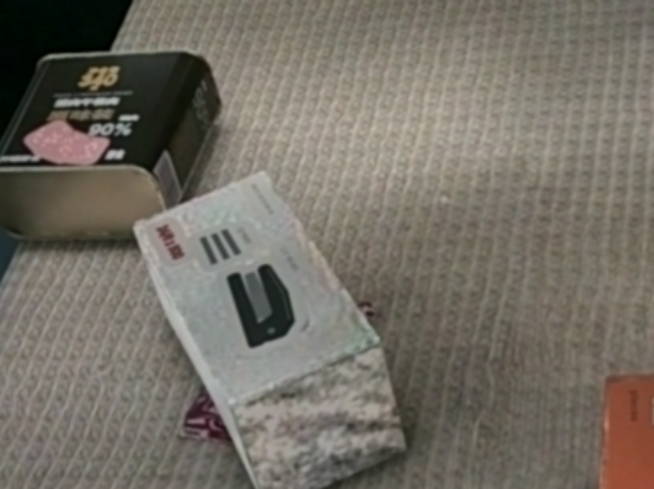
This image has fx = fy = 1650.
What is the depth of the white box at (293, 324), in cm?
67.9
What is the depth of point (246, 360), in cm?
62.4
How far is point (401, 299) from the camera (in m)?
0.719
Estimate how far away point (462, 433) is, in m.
0.649
